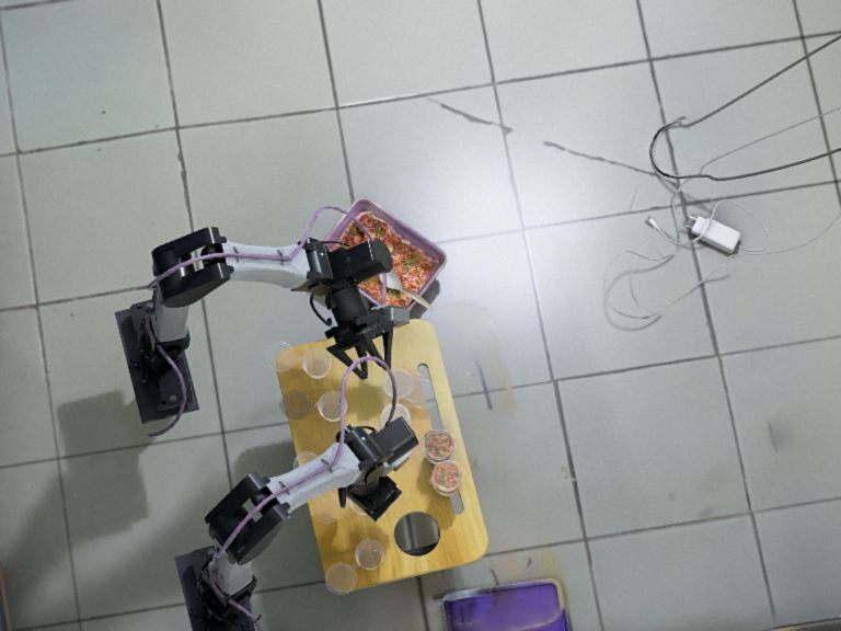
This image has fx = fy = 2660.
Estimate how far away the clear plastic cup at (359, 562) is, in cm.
453.3
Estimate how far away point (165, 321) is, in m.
4.43
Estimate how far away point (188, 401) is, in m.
4.62
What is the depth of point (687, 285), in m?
4.96
